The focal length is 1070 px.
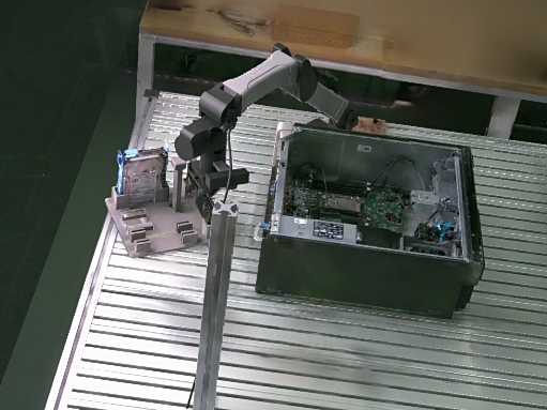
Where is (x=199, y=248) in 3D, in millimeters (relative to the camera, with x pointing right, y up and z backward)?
(-167, -99, -2425)

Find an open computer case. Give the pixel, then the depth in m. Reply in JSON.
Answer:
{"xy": [304, 248], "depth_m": 2.240}

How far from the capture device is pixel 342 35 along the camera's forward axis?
3.373 m

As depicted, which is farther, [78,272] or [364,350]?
[78,272]

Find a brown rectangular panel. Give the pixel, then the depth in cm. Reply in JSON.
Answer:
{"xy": [318, 28], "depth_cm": 339.3}

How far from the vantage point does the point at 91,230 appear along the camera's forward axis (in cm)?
367.3

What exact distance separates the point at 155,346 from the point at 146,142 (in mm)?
692

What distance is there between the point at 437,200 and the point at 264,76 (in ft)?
1.661

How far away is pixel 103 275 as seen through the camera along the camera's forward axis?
7.625 feet

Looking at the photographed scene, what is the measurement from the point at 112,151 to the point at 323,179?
1.579 meters

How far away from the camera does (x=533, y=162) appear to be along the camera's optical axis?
283.5 cm

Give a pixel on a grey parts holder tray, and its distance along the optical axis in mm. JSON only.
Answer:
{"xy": [140, 231], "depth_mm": 2399}

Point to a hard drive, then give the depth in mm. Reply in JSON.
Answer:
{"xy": [132, 177], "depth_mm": 2440}

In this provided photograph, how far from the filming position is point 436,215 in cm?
244.6

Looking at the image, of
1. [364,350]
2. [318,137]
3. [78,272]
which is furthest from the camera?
[78,272]

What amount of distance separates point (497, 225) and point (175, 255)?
0.796 meters

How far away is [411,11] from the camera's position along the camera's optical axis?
3.554 m

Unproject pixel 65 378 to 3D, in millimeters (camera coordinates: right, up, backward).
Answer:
(-408, -341, -2109)

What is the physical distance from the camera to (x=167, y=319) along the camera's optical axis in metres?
2.245

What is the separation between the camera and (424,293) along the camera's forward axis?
2.294 m

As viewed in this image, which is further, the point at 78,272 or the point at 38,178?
the point at 38,178
